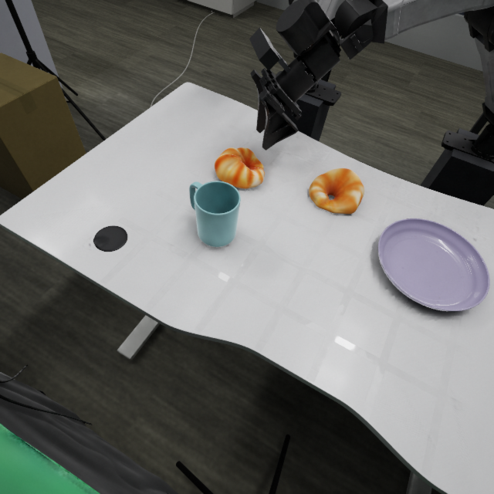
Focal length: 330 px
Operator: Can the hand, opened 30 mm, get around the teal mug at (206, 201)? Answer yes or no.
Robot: no
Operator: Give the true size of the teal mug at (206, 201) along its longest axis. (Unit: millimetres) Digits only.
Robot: 115
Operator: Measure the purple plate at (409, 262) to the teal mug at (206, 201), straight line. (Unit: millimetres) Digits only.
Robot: 393
